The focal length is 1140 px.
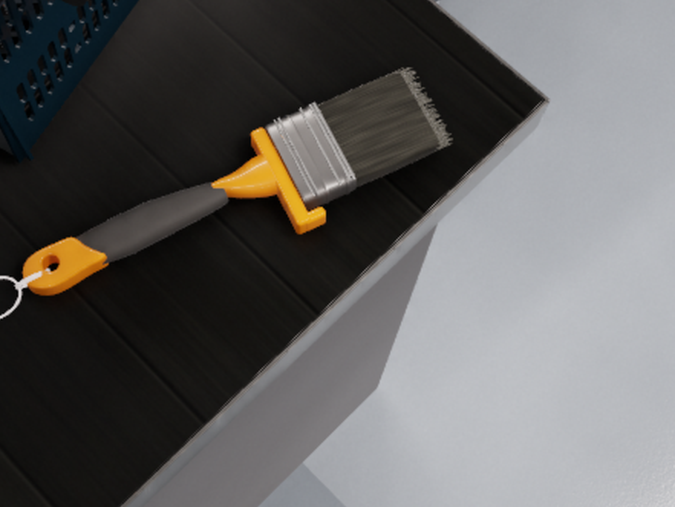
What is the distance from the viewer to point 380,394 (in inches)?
49.94

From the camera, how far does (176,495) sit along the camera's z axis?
0.777 metres

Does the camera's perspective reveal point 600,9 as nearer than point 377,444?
No

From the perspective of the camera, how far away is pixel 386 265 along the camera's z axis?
61.7 cm

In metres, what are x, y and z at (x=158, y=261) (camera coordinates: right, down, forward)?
(-0.093, 0.004, 0.593)

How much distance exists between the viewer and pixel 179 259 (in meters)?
0.594

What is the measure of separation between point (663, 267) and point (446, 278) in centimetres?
25.2

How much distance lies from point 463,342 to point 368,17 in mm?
698

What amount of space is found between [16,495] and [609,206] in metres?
0.953

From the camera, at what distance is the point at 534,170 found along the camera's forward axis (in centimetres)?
136.8

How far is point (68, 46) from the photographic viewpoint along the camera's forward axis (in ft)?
1.916

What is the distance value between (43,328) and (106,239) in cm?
5.6

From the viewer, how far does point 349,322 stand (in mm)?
805

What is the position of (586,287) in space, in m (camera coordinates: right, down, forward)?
(0.285, 0.039, 1.322)

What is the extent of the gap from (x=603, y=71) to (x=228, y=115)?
89.5cm

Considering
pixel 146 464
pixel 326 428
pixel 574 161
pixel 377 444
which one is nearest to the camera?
pixel 146 464

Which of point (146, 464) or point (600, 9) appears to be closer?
point (146, 464)

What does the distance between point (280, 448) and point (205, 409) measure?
0.454 m

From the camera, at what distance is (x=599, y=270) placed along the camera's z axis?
1330mm

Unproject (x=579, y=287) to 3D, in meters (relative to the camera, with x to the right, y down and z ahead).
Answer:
(0.277, 0.039, 1.322)

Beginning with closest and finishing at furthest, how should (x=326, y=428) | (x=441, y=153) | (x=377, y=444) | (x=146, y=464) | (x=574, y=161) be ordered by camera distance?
(x=146, y=464)
(x=441, y=153)
(x=326, y=428)
(x=377, y=444)
(x=574, y=161)

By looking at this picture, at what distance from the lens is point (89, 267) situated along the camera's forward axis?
57.6 centimetres

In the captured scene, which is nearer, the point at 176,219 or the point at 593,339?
the point at 176,219
